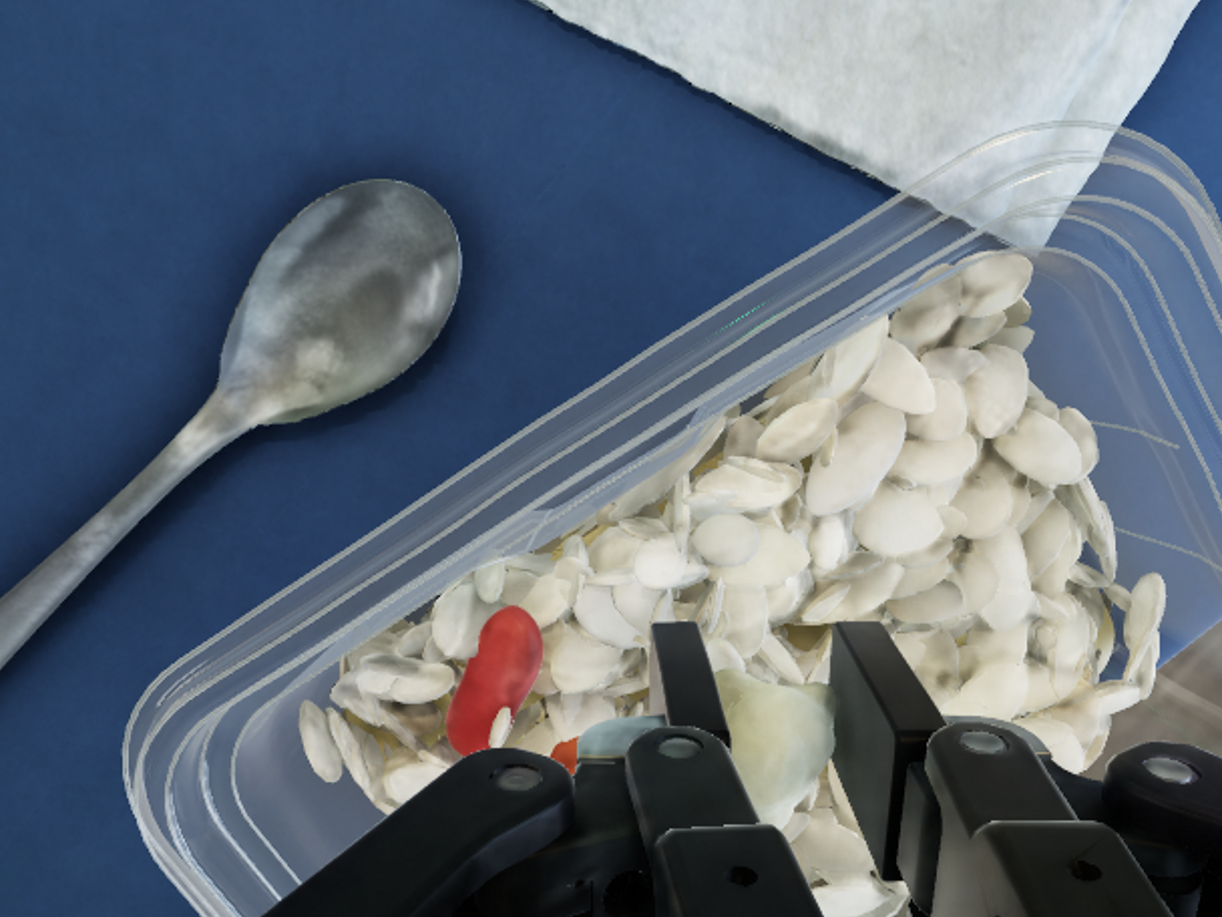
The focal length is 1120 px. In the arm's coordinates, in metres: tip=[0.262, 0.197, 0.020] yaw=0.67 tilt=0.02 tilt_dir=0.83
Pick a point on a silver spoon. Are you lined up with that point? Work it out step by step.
Silver spoon: pixel (280, 346)
Going straight down, the gripper lands at: (737, 619)
Offset right in the image ~ -0.085 m
Offset up in the image ~ 0.042 m
Image right, in the arm's axes = (cos(yaw), sin(yaw)) = (cos(0.67), sin(0.67)) = (0.784, 0.621)
Image up, in the arm's axes = (-sin(yaw), cos(yaw)) = (-0.621, 0.784)
Move = offset right * image right + offset up * image up = -0.085 * (0.784, 0.621) + 0.042 * (-0.621, 0.784) = (-0.093, -0.020) m
Goal = tip + move = (0.262, 0.197) + (-0.093, -0.020) = (0.169, 0.177) m
Length of the move = sqrt((-0.093)**2 + (-0.020)**2) = 0.095 m
Lined up (within 0.02 m)? 0.095 >= 0.02, so no
